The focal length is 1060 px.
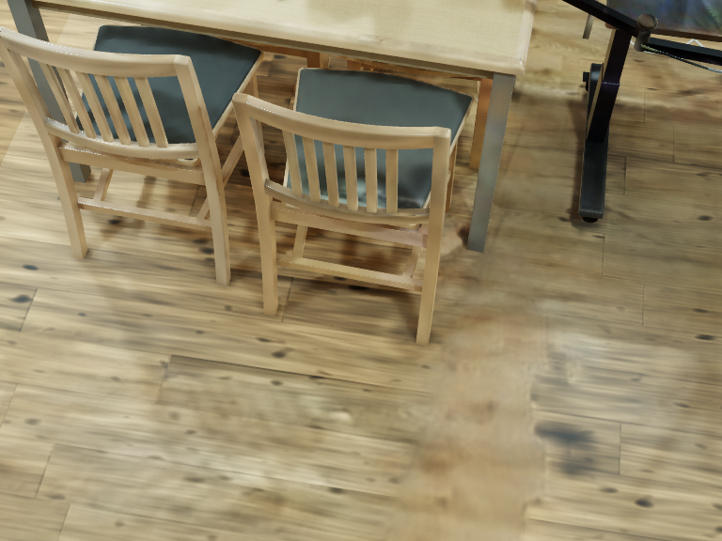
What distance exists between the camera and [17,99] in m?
3.422

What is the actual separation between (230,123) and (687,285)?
1.476 m

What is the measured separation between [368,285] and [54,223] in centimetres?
95.6

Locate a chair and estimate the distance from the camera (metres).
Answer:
[141, 122], 2.525 metres

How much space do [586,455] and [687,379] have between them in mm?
372

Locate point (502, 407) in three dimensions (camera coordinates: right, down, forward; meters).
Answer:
(0.375, 0.362, 2.810)

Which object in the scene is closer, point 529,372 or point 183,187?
point 529,372

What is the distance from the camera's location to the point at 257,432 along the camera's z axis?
2770 millimetres

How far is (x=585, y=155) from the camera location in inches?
124.63

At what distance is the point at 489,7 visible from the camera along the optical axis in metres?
2.534

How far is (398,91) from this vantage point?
2809mm

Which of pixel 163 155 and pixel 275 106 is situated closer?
pixel 275 106

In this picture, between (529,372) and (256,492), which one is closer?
(256,492)

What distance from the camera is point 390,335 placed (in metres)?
2.931

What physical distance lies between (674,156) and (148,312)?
1667 millimetres

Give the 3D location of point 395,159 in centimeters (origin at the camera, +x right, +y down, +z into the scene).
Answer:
(7.4, -23.9, 227.9)

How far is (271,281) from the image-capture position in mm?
2863

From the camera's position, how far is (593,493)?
267.5 centimetres
